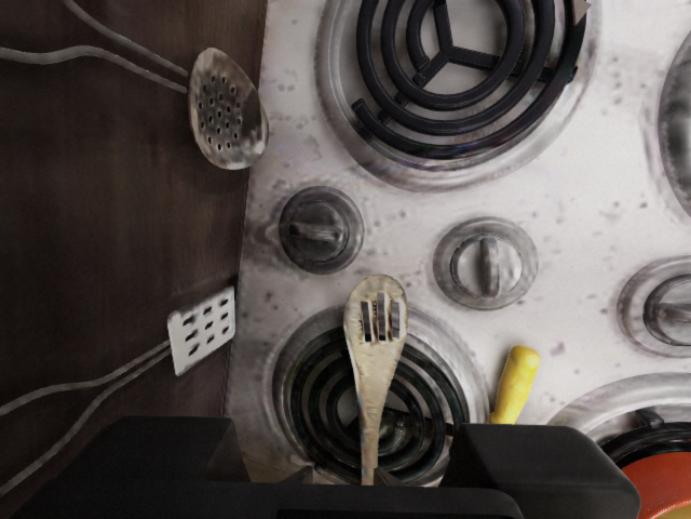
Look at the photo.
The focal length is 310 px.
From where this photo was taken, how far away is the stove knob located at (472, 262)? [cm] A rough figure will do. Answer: Approximately 16 cm.
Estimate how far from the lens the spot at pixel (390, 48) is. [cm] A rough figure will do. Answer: Approximately 15 cm.
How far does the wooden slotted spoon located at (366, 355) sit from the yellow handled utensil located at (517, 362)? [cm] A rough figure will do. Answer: Approximately 8 cm.
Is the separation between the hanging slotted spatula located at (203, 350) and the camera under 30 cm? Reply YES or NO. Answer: YES.
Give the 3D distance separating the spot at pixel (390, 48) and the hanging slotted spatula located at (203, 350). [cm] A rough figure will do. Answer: Approximately 17 cm.
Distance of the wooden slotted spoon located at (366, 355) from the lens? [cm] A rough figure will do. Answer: Approximately 17 cm.
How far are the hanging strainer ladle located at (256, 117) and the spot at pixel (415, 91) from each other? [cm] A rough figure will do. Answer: Approximately 8 cm.
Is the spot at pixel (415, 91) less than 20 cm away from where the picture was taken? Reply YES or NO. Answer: YES.
